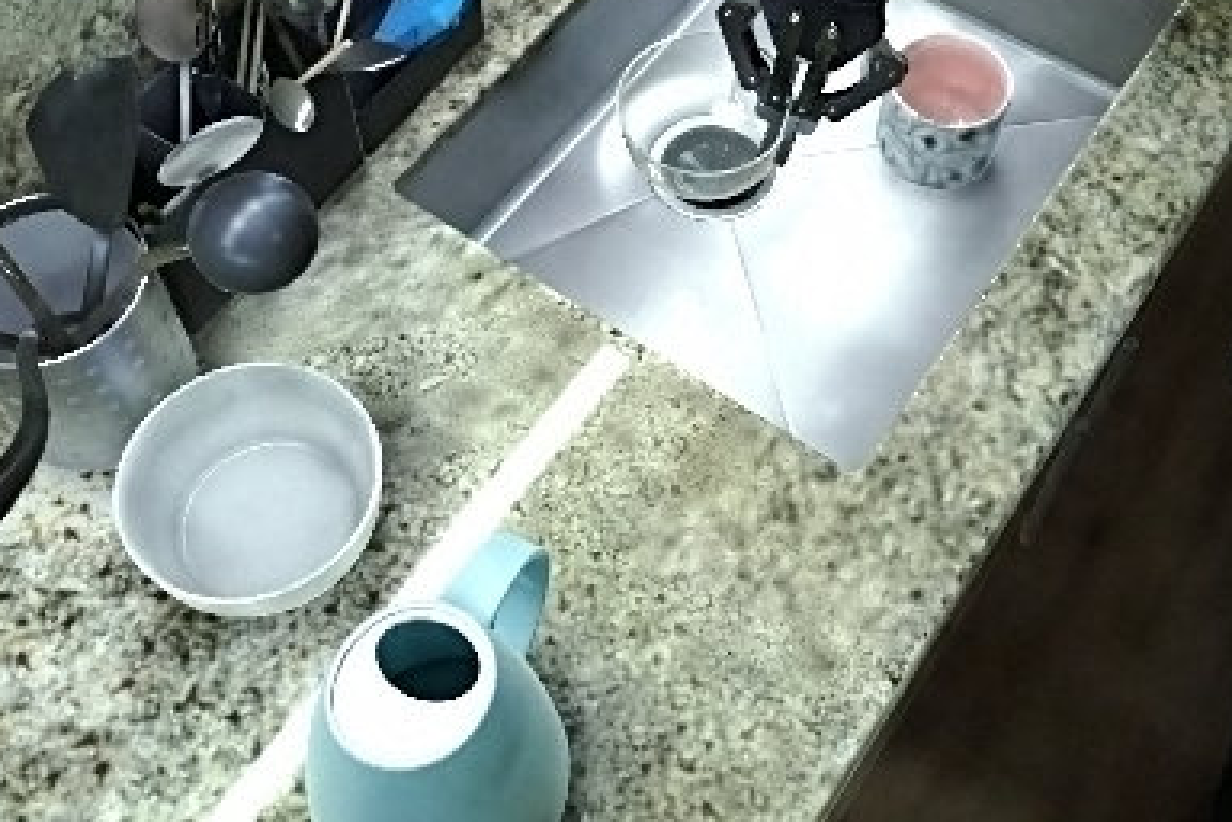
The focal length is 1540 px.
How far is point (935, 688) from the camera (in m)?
1.768
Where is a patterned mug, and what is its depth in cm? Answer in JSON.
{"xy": [973, 88], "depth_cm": 130.3}
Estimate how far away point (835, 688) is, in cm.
88.8
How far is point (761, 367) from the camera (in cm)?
119.3
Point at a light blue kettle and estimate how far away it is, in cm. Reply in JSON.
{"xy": [447, 695], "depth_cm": 87.9}
